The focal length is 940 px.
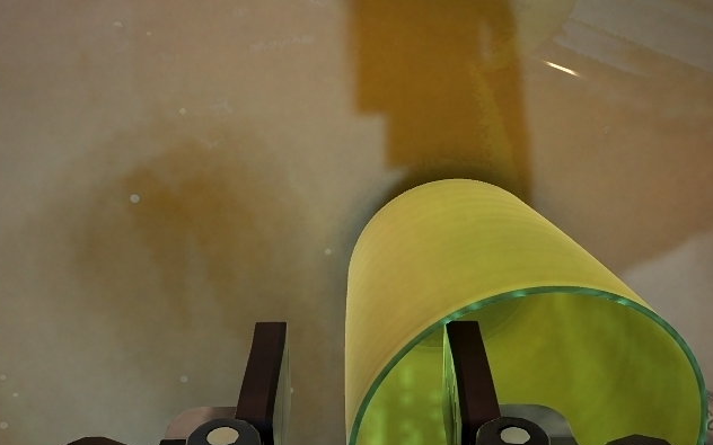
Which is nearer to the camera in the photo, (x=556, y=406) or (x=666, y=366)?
(x=666, y=366)

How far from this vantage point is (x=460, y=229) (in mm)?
210

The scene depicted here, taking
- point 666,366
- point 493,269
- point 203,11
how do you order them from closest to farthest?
point 493,269
point 666,366
point 203,11

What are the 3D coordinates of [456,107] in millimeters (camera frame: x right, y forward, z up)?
(27, 250, 31)

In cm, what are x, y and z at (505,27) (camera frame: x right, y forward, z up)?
(3.8, 24.0, 5.0)

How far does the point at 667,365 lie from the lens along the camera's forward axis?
0.680 ft

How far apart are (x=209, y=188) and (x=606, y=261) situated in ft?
0.39

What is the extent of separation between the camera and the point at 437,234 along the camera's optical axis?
211 mm

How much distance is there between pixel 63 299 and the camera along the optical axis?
25.7 cm

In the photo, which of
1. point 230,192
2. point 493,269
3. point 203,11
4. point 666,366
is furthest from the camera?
point 230,192

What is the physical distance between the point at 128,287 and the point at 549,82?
128 millimetres

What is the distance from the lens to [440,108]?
0.819 ft

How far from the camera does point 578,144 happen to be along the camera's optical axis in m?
0.26

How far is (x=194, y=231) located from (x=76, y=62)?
54mm

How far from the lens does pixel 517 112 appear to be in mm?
253

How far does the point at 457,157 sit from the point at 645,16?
6.0 cm

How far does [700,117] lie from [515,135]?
52mm

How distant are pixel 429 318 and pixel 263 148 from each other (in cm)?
8.8

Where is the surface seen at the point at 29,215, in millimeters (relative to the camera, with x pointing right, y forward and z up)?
(-86, 247, 2)

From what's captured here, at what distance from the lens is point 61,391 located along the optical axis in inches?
10.54

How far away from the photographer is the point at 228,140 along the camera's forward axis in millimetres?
246

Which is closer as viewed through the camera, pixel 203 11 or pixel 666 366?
pixel 666 366
